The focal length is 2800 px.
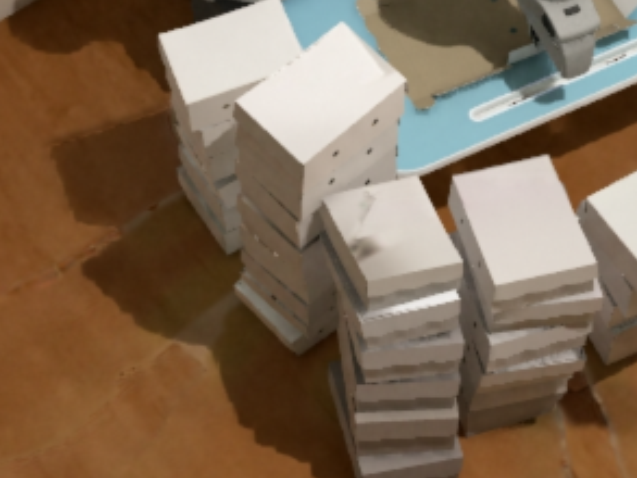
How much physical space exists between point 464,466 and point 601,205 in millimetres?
431

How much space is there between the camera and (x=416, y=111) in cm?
376.9

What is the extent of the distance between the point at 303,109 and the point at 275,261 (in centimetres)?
29.5

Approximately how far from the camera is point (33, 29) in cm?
415.5

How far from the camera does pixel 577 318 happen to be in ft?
11.610

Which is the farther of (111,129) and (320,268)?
(111,129)

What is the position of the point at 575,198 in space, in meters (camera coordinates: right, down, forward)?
(0.365, -0.057, 3.986)

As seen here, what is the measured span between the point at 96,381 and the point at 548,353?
64.9cm

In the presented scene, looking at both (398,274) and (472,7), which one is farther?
(472,7)

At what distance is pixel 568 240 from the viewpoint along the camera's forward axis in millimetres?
3459

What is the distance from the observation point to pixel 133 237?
3959 mm

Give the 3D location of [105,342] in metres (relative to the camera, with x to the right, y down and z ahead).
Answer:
(-0.295, 0.143, 3.869)

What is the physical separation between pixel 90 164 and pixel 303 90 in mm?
662

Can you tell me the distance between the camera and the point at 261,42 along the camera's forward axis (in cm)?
365.2

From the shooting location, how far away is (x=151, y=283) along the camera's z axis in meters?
3.919

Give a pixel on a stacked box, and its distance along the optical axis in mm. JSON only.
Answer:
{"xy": [585, 307], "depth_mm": 3507}

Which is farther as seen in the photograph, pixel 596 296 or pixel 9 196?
pixel 9 196

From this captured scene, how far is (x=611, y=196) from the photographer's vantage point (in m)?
3.575
